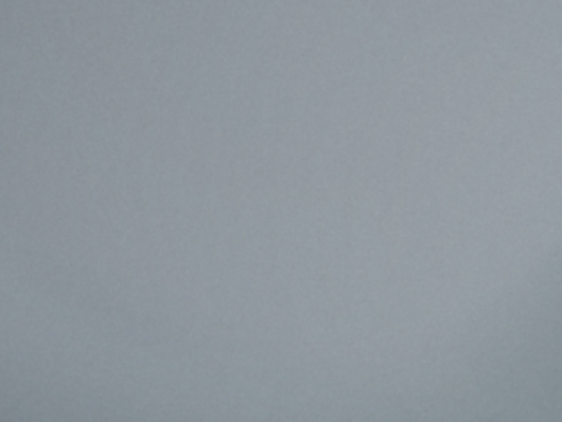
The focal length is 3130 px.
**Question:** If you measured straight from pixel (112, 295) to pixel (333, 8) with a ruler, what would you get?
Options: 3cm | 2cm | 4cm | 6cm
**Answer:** 6cm

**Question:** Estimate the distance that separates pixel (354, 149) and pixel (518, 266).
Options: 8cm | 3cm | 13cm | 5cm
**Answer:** 3cm

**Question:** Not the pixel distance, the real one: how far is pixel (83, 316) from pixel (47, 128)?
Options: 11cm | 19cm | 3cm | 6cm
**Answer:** 3cm

